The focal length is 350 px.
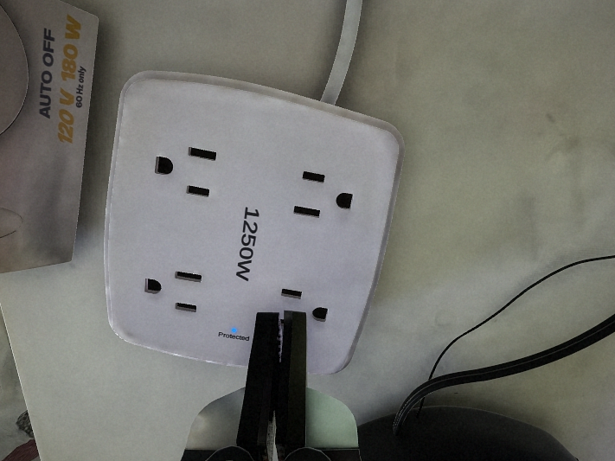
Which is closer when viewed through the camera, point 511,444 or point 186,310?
point 186,310

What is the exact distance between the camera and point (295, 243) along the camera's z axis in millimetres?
127

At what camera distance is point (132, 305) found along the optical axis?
13.3cm

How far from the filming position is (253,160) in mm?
119

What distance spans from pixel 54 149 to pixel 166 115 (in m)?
0.06

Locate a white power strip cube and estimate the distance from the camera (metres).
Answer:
(289, 208), 0.123 metres

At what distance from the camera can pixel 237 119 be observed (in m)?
0.12

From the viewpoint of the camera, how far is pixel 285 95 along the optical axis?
0.12 metres

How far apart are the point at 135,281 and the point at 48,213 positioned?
0.171 feet

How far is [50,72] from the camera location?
12.7 centimetres

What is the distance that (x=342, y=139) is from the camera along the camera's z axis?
0.385 ft

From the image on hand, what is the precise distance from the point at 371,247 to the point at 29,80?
0.439ft

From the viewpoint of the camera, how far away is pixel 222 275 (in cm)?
13.0

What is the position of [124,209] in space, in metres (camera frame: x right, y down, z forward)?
(-0.064, -0.007, 0.123)

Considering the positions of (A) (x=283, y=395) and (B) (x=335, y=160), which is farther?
(B) (x=335, y=160)

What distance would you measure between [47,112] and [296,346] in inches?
4.93

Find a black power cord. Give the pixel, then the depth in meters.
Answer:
(519, 366), 0.150 meters

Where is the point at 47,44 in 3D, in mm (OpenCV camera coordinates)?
(-91, -65, 124)

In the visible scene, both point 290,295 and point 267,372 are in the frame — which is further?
point 290,295
